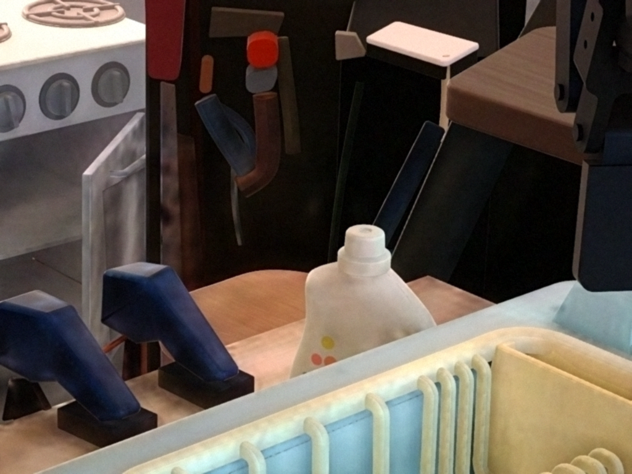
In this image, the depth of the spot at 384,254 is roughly 70.2 cm.
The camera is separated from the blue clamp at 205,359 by 76.9 cm.
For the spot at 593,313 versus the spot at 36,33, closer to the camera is the spot at 593,313.
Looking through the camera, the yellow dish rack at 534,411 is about 62.0 cm away.
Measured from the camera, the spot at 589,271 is 54.8 cm away.
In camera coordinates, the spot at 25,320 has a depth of 75.2 cm.
